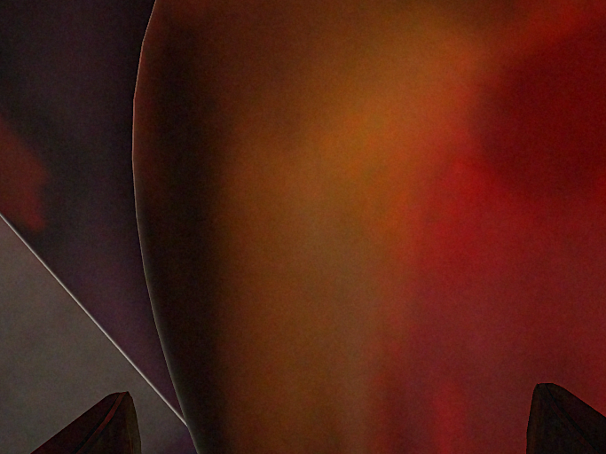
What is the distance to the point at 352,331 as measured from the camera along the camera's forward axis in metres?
0.16

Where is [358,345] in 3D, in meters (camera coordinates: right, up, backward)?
(0.015, -0.031, -0.165)

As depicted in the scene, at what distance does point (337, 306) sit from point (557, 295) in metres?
0.07

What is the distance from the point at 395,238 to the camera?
0.526 feet

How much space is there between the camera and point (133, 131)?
16.4cm

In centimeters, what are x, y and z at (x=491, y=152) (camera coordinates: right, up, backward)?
(5.1, 2.0, -16.2)

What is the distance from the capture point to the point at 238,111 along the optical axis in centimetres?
14.5

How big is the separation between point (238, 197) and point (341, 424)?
68 mm

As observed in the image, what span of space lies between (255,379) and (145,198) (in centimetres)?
5.7

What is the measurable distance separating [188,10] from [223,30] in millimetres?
10

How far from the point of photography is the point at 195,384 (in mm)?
177

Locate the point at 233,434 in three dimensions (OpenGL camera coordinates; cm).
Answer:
(-1.9, -5.8, -17.7)

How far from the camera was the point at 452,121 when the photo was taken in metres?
0.16

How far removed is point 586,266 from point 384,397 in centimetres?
6.9

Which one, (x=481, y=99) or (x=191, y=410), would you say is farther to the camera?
(x=191, y=410)

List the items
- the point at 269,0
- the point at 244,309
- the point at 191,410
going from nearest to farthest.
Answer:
the point at 269,0 → the point at 244,309 → the point at 191,410

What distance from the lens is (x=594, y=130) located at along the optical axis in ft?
0.56

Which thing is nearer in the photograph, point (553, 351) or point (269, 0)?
point (269, 0)

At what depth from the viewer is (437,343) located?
0.17 m

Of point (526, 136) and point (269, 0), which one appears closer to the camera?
point (269, 0)

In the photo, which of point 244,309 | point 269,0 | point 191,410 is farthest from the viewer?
point 191,410

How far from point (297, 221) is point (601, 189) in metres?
0.09

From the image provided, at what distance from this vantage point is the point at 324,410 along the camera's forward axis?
0.558 feet
